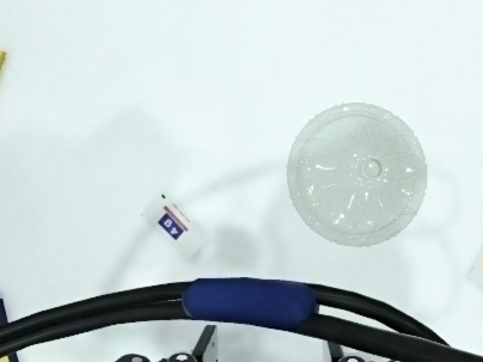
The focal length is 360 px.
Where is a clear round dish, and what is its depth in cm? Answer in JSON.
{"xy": [342, 159], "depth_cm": 27.1}
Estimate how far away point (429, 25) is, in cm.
32.7
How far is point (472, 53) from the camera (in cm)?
32.4
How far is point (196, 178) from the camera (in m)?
0.302
